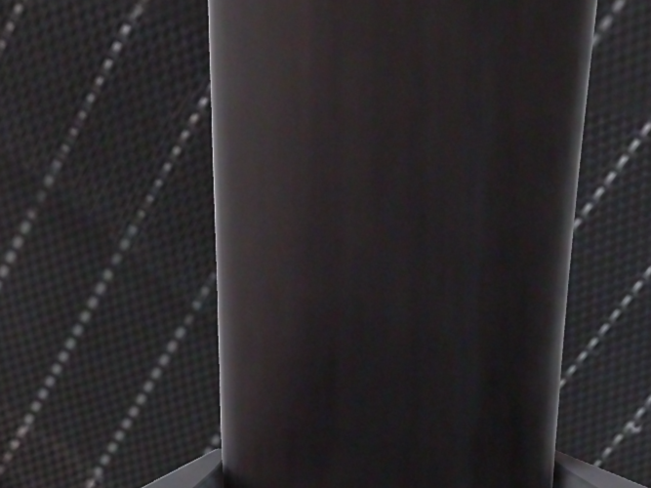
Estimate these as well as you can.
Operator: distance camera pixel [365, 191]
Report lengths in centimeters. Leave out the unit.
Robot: 8.9
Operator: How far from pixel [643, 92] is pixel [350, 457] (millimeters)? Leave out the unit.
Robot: 111
